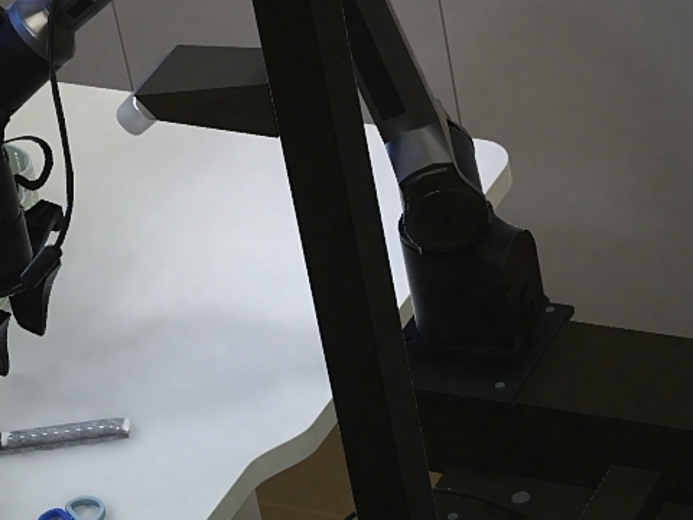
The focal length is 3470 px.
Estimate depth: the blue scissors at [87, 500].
2.57 m
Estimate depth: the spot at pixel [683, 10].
3.48 m
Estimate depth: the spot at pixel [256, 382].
2.67 m
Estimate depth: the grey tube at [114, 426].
2.63 m
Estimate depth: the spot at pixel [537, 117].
3.64 m
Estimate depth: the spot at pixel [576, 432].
2.55 m
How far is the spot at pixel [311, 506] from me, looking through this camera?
3.74 m
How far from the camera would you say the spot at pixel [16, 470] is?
2.63 m
